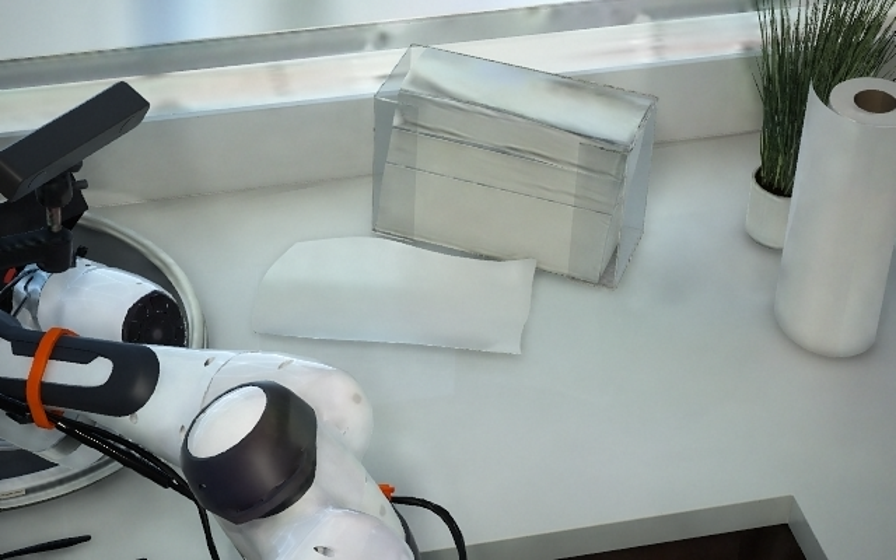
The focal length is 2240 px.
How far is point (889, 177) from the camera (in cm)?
213.9
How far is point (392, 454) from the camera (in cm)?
213.0
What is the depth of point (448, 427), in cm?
216.4
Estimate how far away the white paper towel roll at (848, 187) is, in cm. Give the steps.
True span ≈ 29.3 cm
Edges: (821, 354), (866, 77)
Span in pixels = √((866 − 821)² + (354 − 77)²) = 281 px
Depth = focal length × true span ÷ span in pixels = 2240 × 29.3 ÷ 281 = 233.6 cm
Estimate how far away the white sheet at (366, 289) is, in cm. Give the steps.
True span ≈ 28.0 cm
Edges: (262, 281), (530, 302)
Span in pixels = √((530 − 262)² + (302 − 281)²) = 269 px
Depth = focal length × true span ÷ span in pixels = 2240 × 28.0 ÷ 269 = 233.2 cm
